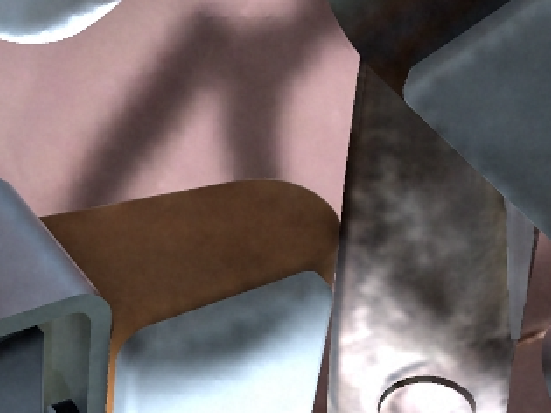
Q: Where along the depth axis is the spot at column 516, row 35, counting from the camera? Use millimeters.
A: roughly 66 mm
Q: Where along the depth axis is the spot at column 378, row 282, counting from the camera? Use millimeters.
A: roughly 130 mm
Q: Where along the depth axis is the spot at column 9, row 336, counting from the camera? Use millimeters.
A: roughly 107 mm
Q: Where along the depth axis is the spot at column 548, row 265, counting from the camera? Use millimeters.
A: roughly 229 mm
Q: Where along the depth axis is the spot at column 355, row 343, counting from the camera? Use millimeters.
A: roughly 135 mm
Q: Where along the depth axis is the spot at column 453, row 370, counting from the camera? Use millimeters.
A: roughly 136 mm
